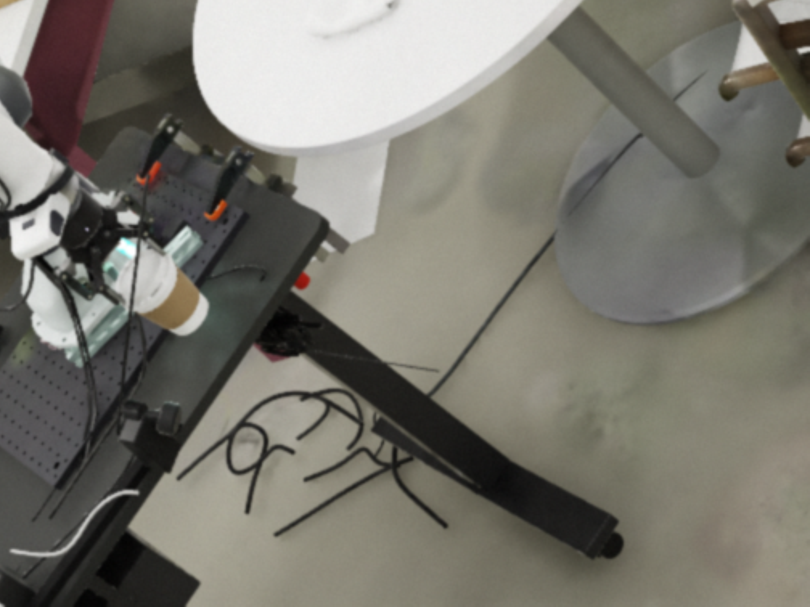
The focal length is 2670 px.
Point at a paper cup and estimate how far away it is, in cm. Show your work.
Position in the image: (184, 310)
Opposite edges: (161, 325), (194, 285)
Size in the image = sqrt((194 - 161)^2 + (325 - 285)^2) = 52 px
Physical size ≈ 6.6 cm
Distance = focal length * physical size / size in the image = 2670 * 6.6 / 52 = 338.9 cm
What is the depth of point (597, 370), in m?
4.258
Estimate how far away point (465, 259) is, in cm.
464.1
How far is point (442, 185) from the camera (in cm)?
480.3
